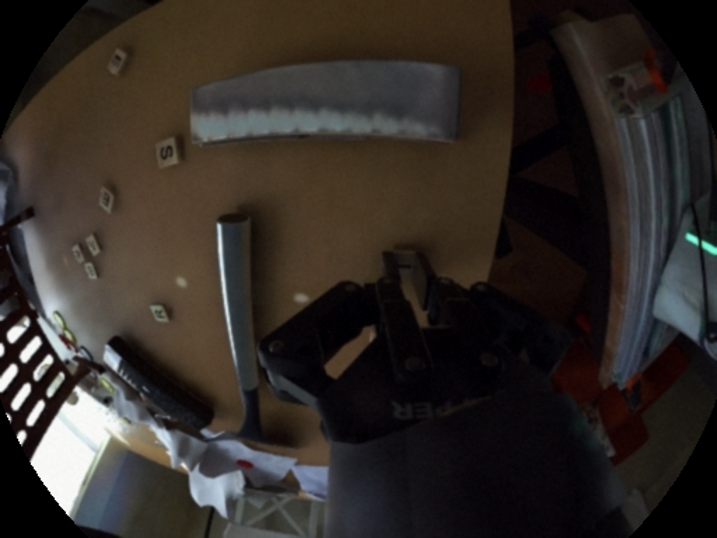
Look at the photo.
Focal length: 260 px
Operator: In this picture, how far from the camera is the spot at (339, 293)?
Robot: Close to 0.12 meters.
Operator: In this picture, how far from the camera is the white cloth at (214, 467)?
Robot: Close to 0.33 meters.
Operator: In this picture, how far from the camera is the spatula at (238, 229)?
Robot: Close to 0.14 meters.
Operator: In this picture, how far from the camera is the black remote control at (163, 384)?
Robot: Close to 0.22 meters.
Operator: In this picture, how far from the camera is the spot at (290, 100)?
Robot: Close to 0.09 meters.
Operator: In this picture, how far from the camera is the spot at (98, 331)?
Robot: Close to 0.22 meters.
